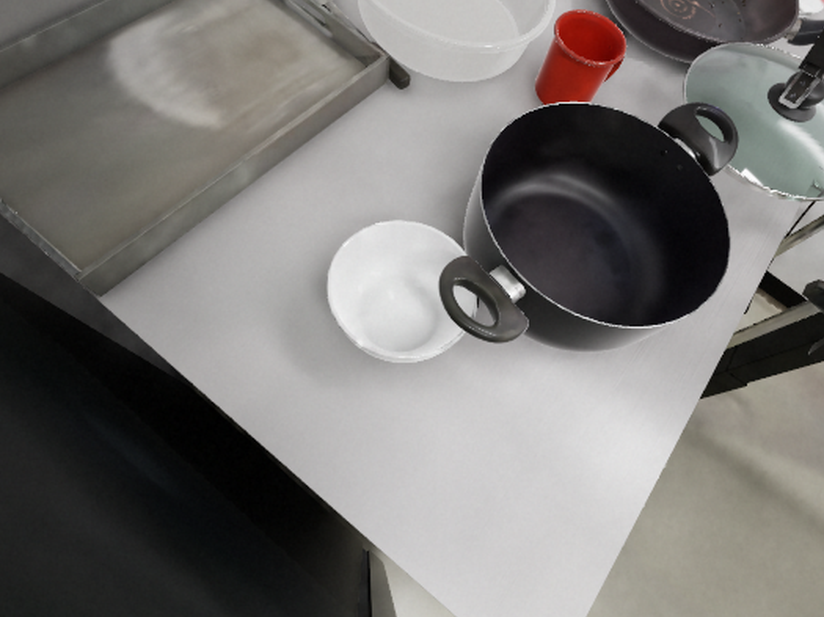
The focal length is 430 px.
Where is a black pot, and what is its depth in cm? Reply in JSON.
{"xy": [636, 226], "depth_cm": 51.3}
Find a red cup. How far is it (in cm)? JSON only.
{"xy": [590, 55], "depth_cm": 56.4}
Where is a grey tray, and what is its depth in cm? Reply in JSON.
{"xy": [198, 123], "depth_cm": 47.7}
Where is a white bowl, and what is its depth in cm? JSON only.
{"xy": [399, 273], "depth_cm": 44.0}
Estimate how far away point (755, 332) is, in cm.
56.8
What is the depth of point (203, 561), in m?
0.286
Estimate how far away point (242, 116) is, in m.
0.489
